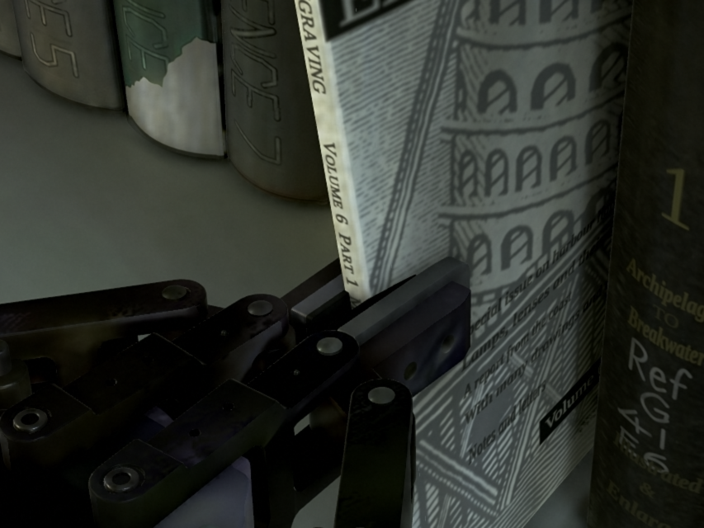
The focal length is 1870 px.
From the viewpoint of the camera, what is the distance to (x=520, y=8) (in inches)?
14.79

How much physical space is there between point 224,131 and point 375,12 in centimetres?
24.0

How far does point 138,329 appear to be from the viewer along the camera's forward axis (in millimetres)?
381

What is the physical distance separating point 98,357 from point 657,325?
0.12 metres

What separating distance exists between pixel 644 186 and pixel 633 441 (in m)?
0.08

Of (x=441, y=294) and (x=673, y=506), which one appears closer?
(x=441, y=294)

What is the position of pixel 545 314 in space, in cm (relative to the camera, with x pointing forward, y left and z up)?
(44.0, -4.5, -1.2)

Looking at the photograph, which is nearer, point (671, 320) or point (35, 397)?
point (35, 397)

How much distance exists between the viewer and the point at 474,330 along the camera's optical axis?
41.6 centimetres

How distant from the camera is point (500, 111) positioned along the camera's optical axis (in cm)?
38.7

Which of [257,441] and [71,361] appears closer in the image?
[257,441]

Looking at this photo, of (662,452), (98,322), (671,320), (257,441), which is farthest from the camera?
(662,452)

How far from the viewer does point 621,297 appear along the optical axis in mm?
422

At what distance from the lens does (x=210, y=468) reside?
1.108 ft

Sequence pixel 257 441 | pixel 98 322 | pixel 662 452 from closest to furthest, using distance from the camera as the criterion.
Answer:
pixel 257 441 → pixel 98 322 → pixel 662 452

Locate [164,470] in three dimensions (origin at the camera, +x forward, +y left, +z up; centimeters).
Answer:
(32.9, 3.3, -3.6)

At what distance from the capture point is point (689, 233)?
39.1 centimetres

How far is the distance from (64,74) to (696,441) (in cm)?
26.6

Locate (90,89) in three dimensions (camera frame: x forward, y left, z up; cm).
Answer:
(60.4, 8.4, 5.6)

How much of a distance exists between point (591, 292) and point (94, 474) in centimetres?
16.6

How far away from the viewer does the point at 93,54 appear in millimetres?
593

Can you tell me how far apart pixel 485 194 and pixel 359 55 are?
5.8 centimetres

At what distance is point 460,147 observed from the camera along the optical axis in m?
0.38
